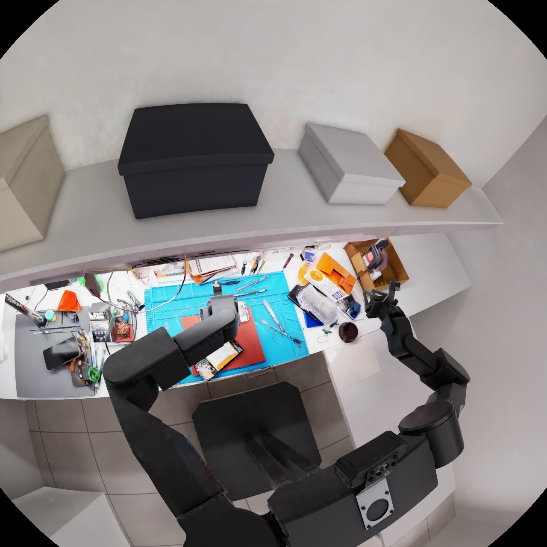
how much further is point x=293, y=371 than point x=366, y=311 from the cam
(Unit: cm) Round it. Number only. 81
point x=386, y=376 vs point x=368, y=517, which is further away point x=386, y=376
does the storage box seen at x=184, y=168 exceed 80 cm in distance from the camera No
Please compute the straight-line distance between the storage box seen at x=184, y=168 and point x=321, y=383. (Unit: cm) Round it. Number only. 159
I'd like to know the distance between point x=281, y=16 and point x=293, y=371. (Unit: cm) Round it. Number only. 171
Is point x=101, y=466 nearer to the point the photo was taken from than point x=281, y=16? No
Checking: how far is point x=321, y=383 from my camera right now? (Unit: cm) Round it. Number only. 152
